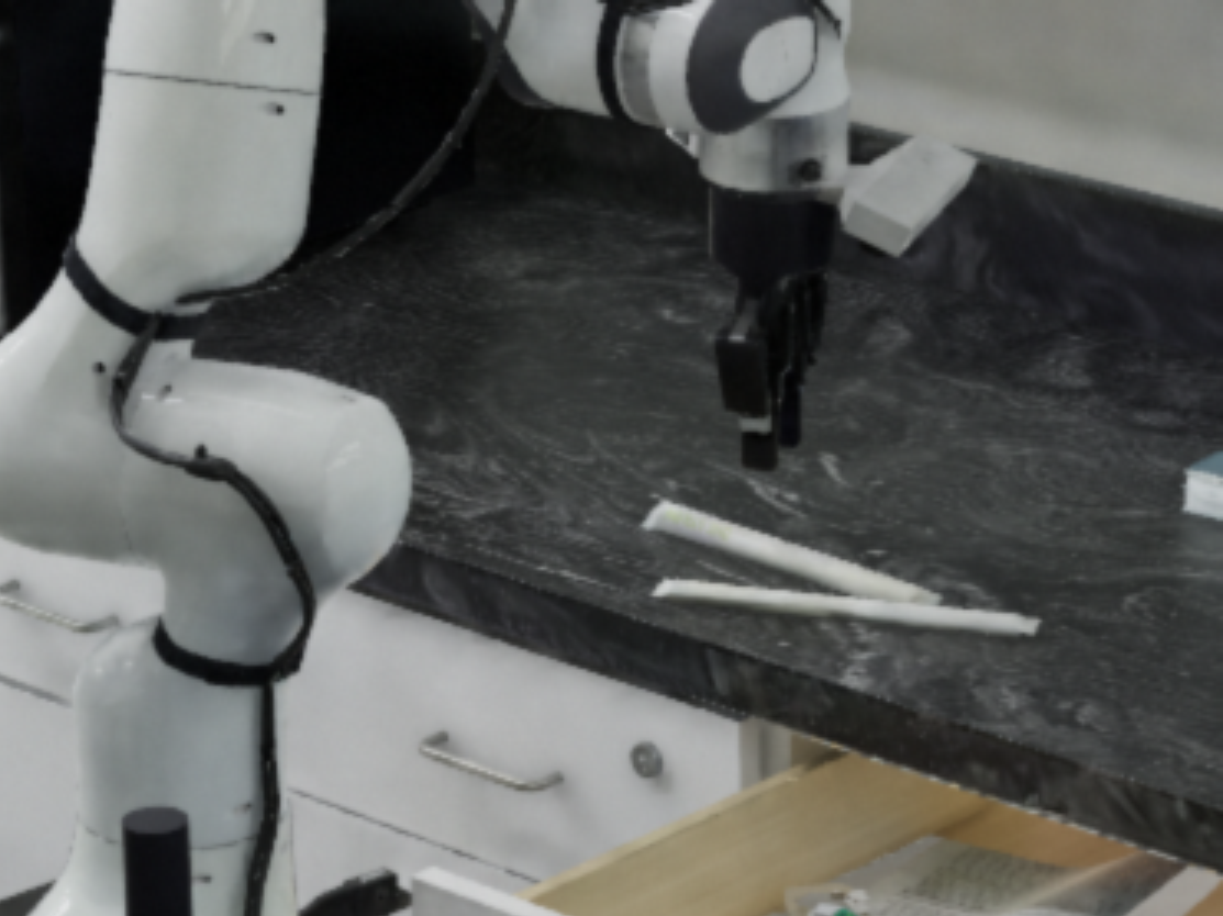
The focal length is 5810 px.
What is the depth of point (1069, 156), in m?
3.998
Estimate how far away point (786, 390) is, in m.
3.498
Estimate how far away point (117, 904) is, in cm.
301.3
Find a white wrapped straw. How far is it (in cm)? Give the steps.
Pixel: (684, 594)
Edge pixels: (656, 588), (1034, 627)
Size in pixels = sqrt((1034 - 656)^2 + (627 - 588)^2) = 380 px
True size ≈ 23.6 cm
Distance from the camera = focal length * true size / size in pixels = 5810 * 23.6 / 380 = 360.8 cm
